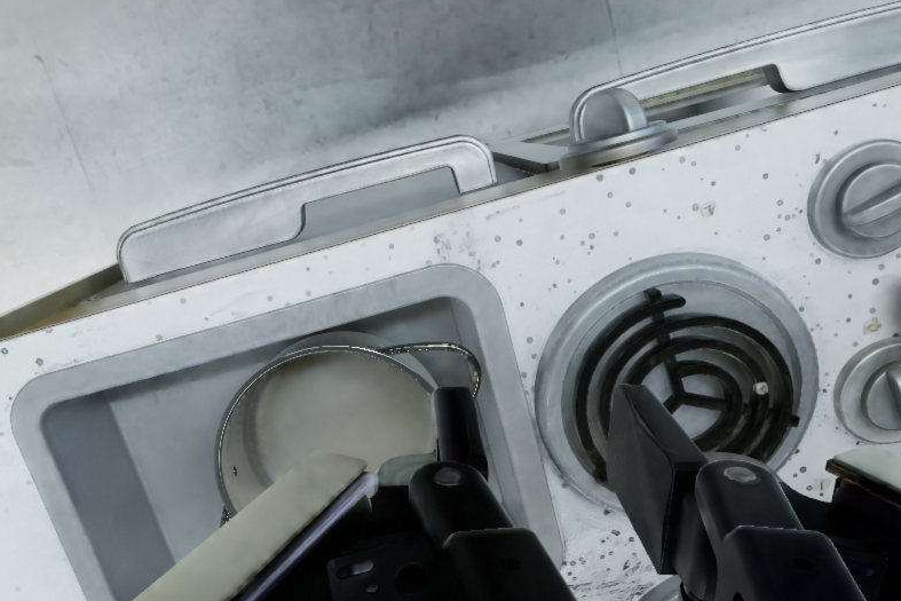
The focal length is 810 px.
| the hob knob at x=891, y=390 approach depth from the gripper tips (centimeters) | 19.8 |
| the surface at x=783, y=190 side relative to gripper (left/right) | right |
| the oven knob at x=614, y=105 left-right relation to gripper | right |
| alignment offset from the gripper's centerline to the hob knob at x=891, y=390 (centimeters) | right: 20.8, then down: 7.8 |
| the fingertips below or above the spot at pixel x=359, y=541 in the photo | above |
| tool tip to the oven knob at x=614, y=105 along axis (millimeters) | 265 |
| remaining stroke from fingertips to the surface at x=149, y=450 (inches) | 10.9 |
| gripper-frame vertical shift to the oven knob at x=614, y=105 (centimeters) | up: 4.6 |
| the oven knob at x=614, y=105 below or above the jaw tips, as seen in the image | above |
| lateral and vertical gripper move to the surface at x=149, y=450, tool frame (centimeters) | left: 17.3, then down: 15.1 |
